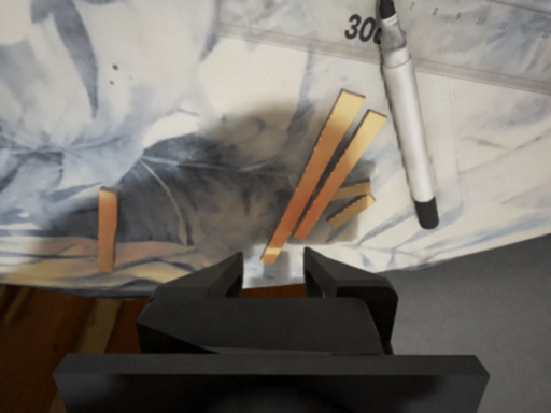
Depth difference? the spot at column 527, row 254 vs. the marker pen near column 407, row 83.
0.132 meters
Is it the spot at column 454, row 374 or the spot at column 434, row 204 that's closer to the camera?
the spot at column 454, row 374
Tell me which of the spot at column 380, row 354 and the tan strip near column 322, row 198 is more distant from the lens.
the tan strip near column 322, row 198
